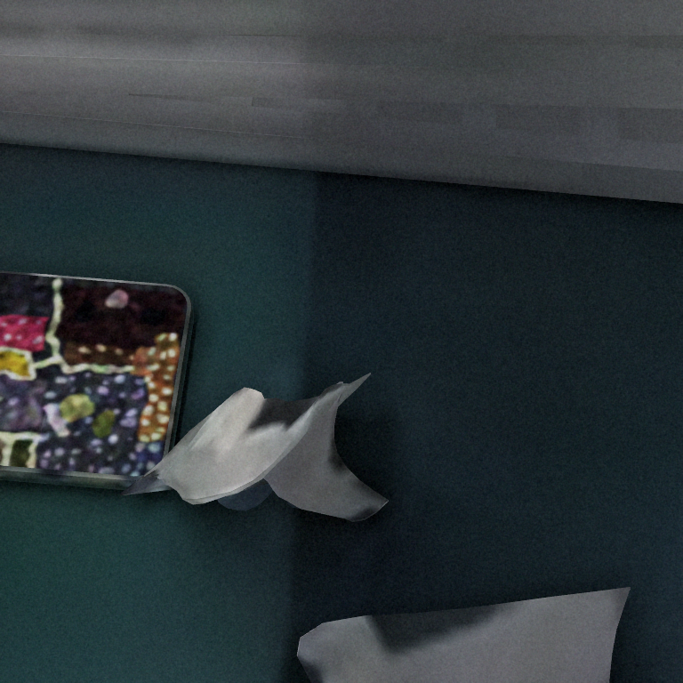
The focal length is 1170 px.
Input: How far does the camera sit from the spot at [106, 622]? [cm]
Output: Along the camera's viewing axis, the spot at [106, 622] is 38.0 cm out.
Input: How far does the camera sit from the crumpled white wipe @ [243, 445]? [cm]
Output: Along the camera's viewing axis, the crumpled white wipe @ [243, 445] is 36.7 cm out.
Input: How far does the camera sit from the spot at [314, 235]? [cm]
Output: Along the camera's viewing axis, the spot at [314, 235] is 46.2 cm out.
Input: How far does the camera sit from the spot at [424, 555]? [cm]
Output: Along the camera's viewing axis, the spot at [424, 555] is 39.6 cm out.
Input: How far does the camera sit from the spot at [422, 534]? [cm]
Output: Along the camera's viewing axis, the spot at [422, 534] is 40.0 cm out.
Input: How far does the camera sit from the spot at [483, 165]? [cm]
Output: Along the camera's viewing axis, the spot at [483, 165] is 46.6 cm out.
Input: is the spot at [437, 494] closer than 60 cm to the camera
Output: Yes
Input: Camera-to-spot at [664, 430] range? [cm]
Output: From the lens, the spot at [664, 430] is about 42.4 cm away.
